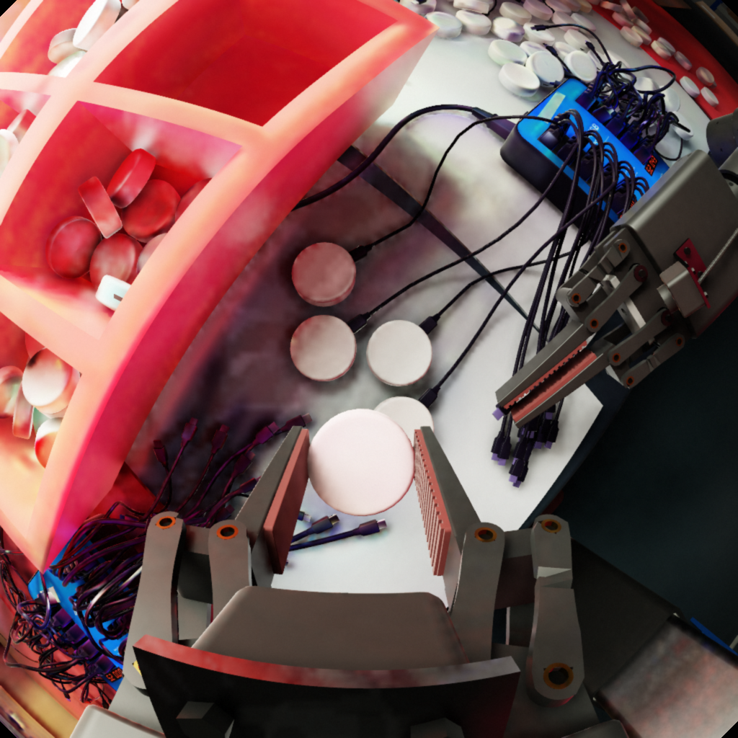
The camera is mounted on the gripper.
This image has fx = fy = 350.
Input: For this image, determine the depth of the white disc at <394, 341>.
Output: roughly 10.1 inches
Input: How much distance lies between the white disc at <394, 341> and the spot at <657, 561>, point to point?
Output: roughly 68.0 inches
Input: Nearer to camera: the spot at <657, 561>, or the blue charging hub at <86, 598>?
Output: the blue charging hub at <86, 598>
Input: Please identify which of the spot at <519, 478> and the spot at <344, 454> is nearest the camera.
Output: the spot at <344, 454>
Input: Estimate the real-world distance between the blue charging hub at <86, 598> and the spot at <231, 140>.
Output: roughly 12.1 inches
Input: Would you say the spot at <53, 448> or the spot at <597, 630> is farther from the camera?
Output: the spot at <597, 630>
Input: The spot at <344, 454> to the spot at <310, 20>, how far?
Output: roughly 11.9 inches
